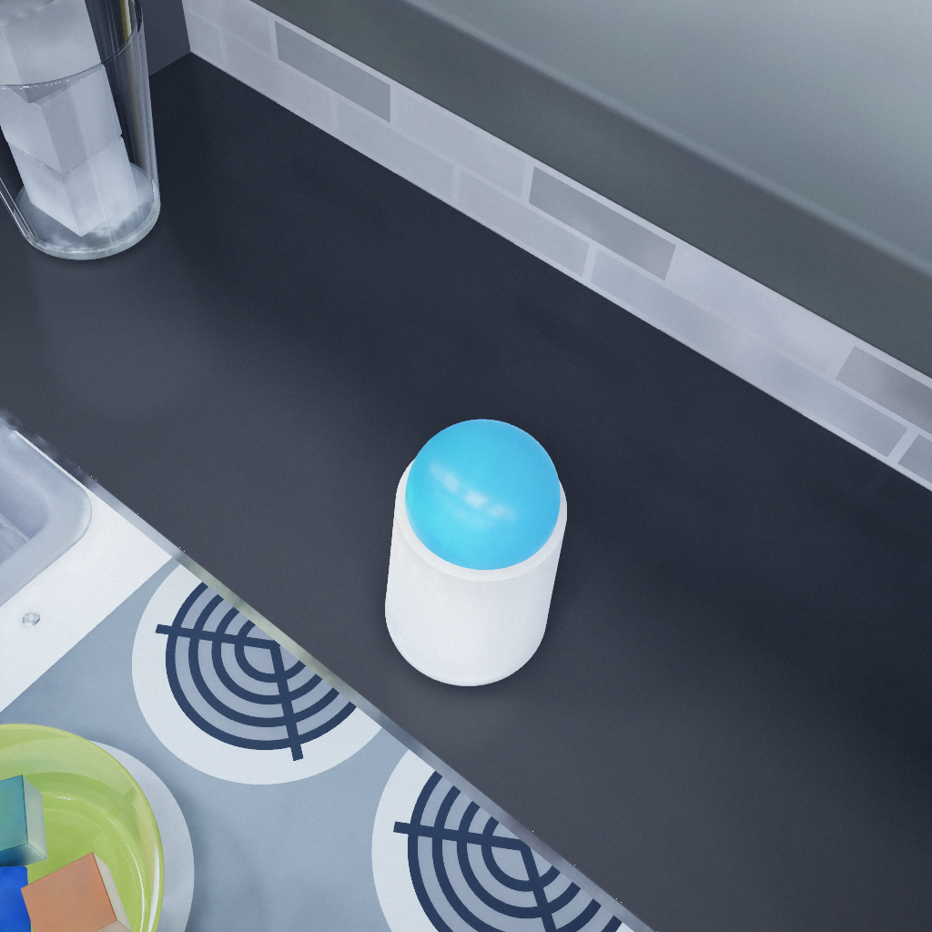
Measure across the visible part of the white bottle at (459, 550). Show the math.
Real span ≈ 3.0 cm
Opposite edges: (391, 544), (558, 561)
Apparent span = √((558 − 391)² + (561 − 544)²) = 168 px
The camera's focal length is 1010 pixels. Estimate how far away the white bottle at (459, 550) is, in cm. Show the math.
Depth = focal length × real span / apparent span = 1010 × 3.0 / 168 = 18.0 cm
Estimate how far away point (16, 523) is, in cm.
52.3
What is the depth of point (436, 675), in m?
0.206
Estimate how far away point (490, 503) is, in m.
0.166
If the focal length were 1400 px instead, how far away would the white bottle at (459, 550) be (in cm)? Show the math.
Depth = focal length × real span / apparent span = 1400 × 3.0 / 168 = 25.0 cm
